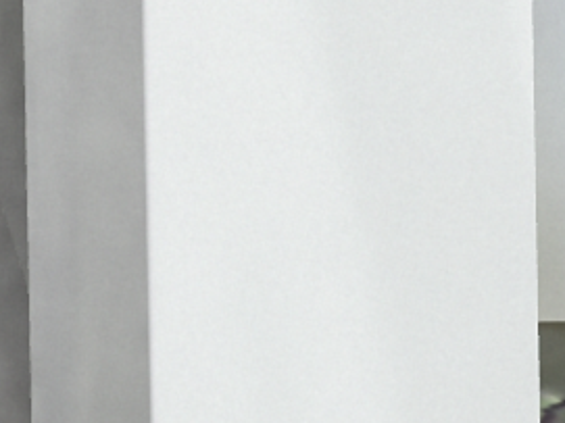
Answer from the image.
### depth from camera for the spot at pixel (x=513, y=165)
23.5 cm

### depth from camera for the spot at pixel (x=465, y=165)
21.3 cm

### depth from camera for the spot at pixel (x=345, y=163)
17.2 cm

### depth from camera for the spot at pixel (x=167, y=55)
13.4 cm

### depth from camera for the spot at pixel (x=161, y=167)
13.2 cm

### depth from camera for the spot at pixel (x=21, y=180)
18.0 cm

